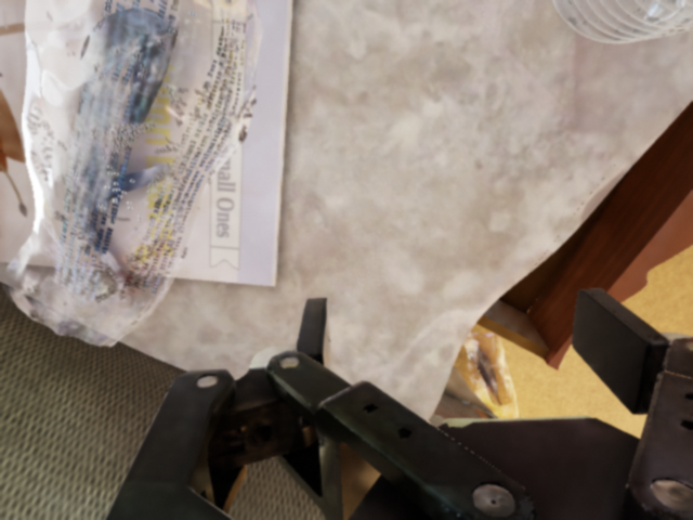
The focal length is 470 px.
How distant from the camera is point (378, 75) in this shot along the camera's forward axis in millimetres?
228

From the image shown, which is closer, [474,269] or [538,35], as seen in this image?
[538,35]

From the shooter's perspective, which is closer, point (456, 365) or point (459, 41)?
point (459, 41)

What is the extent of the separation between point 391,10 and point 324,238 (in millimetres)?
115

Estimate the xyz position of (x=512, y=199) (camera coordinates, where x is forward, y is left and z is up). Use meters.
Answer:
(0.244, -0.086, 0.031)

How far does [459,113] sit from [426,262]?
3.10 inches

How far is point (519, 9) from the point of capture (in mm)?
215

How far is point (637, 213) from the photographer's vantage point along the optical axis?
428 mm

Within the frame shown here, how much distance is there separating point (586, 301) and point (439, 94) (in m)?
0.127

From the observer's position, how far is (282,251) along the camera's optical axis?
0.853ft

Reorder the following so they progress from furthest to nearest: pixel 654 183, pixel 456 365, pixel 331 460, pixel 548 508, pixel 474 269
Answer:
pixel 456 365 → pixel 654 183 → pixel 474 269 → pixel 331 460 → pixel 548 508

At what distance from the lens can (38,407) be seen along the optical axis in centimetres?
21.7

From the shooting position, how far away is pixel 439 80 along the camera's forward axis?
22.7 cm

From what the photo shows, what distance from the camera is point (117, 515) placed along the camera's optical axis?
0.073 metres

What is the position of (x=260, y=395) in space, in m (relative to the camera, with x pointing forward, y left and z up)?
(0.110, 0.020, -0.032)

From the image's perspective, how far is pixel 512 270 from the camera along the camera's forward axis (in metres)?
0.257

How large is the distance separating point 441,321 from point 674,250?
25.9cm
